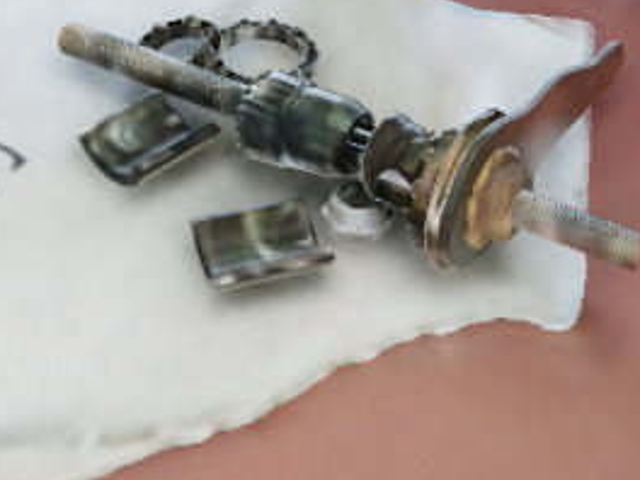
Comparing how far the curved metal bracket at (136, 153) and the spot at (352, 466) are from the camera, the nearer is the spot at (352, 466).
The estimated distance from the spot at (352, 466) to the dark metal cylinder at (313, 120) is 89 mm.
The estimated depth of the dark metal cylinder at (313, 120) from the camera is 376 mm.
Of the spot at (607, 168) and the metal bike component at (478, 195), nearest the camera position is the metal bike component at (478, 195).
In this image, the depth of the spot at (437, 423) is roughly 347 mm.
